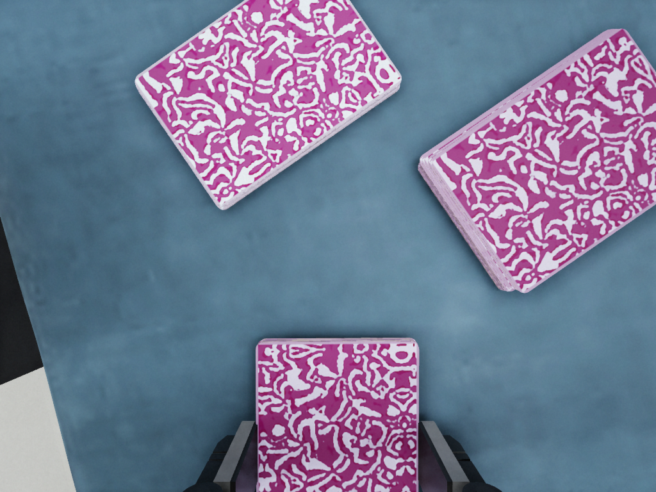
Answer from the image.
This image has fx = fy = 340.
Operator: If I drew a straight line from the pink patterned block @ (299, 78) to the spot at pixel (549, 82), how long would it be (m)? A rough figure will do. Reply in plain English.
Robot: Taking depth into account, the pink patterned block @ (299, 78) and the spot at pixel (549, 82) are 0.10 meters apart.
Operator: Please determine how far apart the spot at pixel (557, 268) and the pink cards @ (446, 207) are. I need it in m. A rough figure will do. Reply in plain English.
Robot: Taking depth into account, the spot at pixel (557, 268) and the pink cards @ (446, 207) are 0.05 meters apart.
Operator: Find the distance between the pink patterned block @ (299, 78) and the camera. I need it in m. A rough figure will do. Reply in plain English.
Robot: The distance from the camera to the pink patterned block @ (299, 78) is 0.14 meters.
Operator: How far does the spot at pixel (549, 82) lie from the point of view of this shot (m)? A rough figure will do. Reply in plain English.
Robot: Looking through the camera, the spot at pixel (549, 82) is about 0.13 meters away.
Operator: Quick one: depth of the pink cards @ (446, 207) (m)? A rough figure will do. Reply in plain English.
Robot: The image puts the pink cards @ (446, 207) at a depth of 0.14 meters.
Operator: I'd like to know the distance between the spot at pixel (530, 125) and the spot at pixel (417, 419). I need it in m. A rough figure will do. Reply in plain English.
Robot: Measured point to point, the spot at pixel (530, 125) and the spot at pixel (417, 419) are 0.12 meters apart.
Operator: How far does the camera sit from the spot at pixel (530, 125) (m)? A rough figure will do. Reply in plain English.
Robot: The estimated depth of the spot at pixel (530, 125) from the camera is 0.13 meters.
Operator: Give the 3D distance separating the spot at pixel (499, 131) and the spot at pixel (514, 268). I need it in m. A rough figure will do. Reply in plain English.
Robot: The spot at pixel (499, 131) and the spot at pixel (514, 268) are 0.05 meters apart.
